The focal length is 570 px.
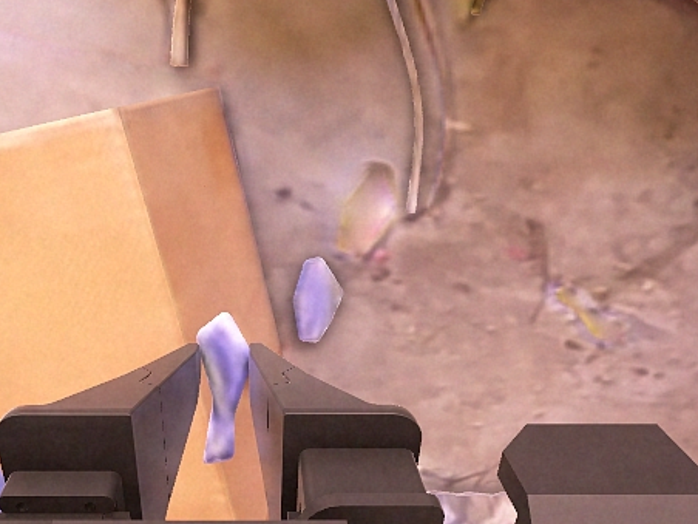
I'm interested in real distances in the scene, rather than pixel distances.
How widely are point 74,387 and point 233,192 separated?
16.9 cm

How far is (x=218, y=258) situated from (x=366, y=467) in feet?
0.750

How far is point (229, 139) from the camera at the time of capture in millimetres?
390

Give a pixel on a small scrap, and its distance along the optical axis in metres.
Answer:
[226,368], 0.180 metres

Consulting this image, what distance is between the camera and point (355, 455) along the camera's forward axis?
4.66 inches

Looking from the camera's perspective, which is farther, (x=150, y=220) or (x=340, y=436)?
(x=150, y=220)

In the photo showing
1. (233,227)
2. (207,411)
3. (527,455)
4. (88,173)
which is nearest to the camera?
(527,455)

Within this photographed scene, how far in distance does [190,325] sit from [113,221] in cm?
6.2

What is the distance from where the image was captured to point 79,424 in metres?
0.108

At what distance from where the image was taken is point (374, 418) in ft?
0.386

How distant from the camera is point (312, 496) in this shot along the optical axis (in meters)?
0.107

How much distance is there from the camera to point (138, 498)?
11.8 centimetres

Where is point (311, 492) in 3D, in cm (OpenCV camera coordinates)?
(-0.8, 4.4, 10.8)

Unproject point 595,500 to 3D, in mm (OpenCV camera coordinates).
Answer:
(40, 40, 102)

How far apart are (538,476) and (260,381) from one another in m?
0.071

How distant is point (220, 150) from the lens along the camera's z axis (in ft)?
1.190

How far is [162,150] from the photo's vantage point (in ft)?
0.869
